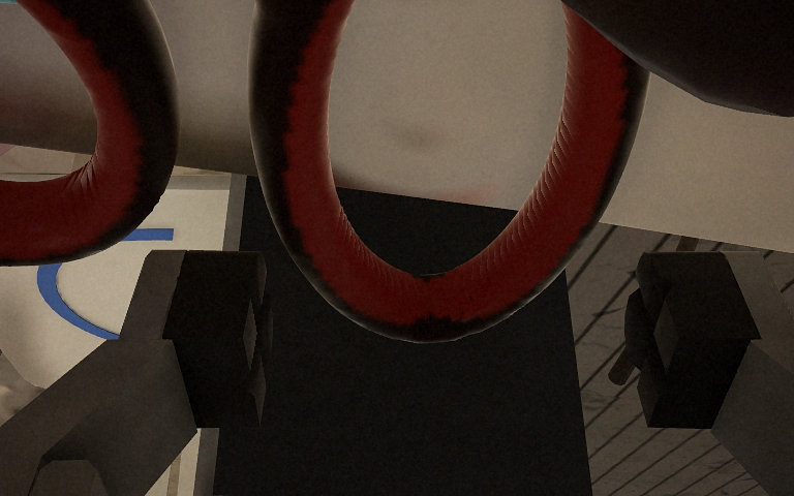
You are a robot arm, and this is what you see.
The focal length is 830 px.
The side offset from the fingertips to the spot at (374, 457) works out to 15 mm to the left.
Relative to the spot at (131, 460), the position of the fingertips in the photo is higher.
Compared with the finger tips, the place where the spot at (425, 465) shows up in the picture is lower.
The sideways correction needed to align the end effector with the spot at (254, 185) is 65 mm to the left.
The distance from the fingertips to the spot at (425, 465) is 197 mm.
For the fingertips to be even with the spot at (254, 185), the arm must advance 182 mm.
